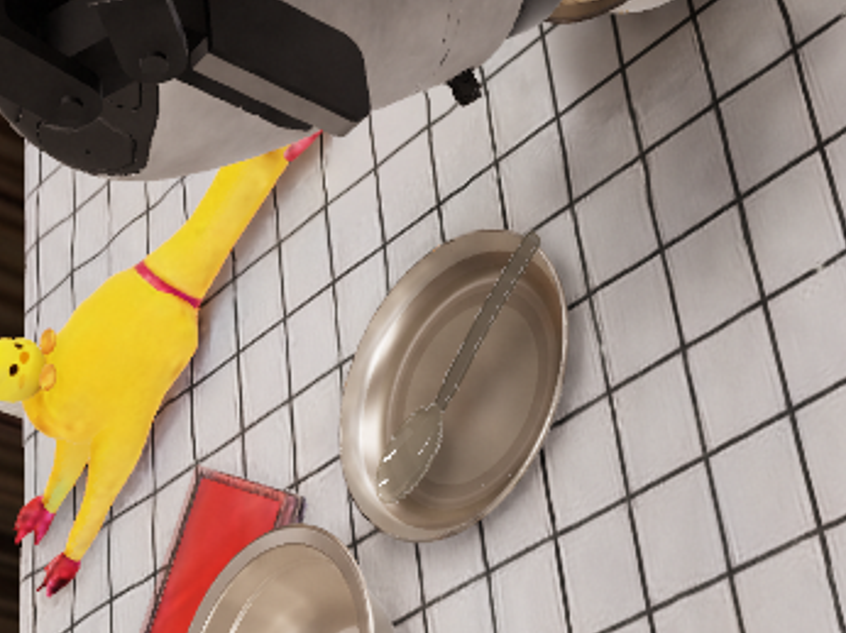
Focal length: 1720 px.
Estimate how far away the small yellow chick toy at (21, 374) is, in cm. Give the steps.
Real size ≈ 3.1 cm
Edge pixels: (13, 340), (27, 398)
Apparent size = √((27 - 13)² + (398 - 340)²) = 60 px
Depth = focal length × real size / apparent size = 1720 × 3.1 / 60 = 88.9 cm
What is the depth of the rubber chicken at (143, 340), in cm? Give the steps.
Real size ≈ 6.3 cm
Edge pixels: (78, 305), (185, 364)
Apparent size = √((185 - 78)² + (364 - 305)²) = 122 px
Depth = focal length × real size / apparent size = 1720 × 6.3 / 122 = 88.8 cm
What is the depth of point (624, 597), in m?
0.640
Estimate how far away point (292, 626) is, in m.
0.770
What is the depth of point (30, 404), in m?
0.907
